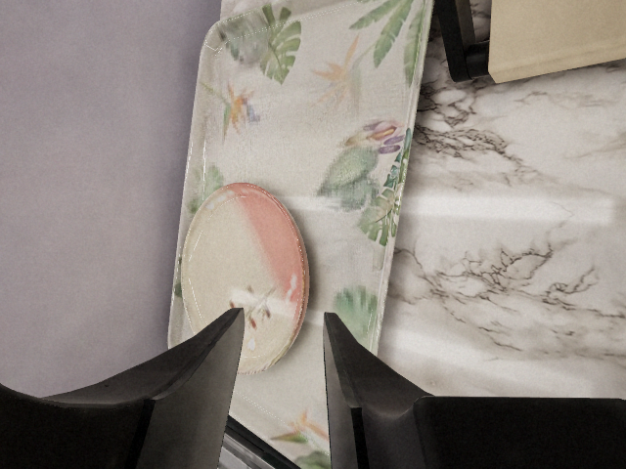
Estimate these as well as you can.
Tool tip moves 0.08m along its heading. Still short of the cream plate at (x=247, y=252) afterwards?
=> Yes
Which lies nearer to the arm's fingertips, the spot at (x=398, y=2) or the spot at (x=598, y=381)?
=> The spot at (x=598, y=381)
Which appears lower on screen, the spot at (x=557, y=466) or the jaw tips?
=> The spot at (x=557, y=466)
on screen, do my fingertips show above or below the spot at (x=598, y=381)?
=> Above
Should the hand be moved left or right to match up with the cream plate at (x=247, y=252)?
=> Left
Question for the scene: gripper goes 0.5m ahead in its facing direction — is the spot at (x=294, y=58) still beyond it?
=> No
